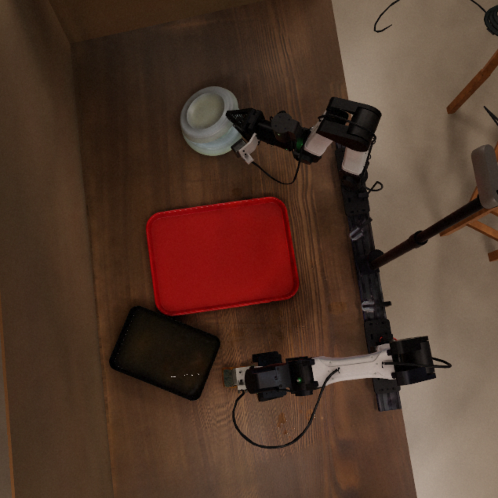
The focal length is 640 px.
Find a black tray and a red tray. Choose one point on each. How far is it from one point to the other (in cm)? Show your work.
Black tray: at (143, 358), depth ~ 175.4 cm
Red tray: at (181, 249), depth ~ 181.2 cm
Difference in the image plane ~ 31.7 cm
Depth difference = 181.2 - 175.4 = 5.8 cm
Distance = sqrt(difference in the image plane**2 + depth difference**2) = sqrt(31.7**2 + 5.8**2) = 32.2 cm
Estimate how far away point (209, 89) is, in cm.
184.3
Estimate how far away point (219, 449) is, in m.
1.72
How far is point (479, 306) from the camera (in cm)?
253.6
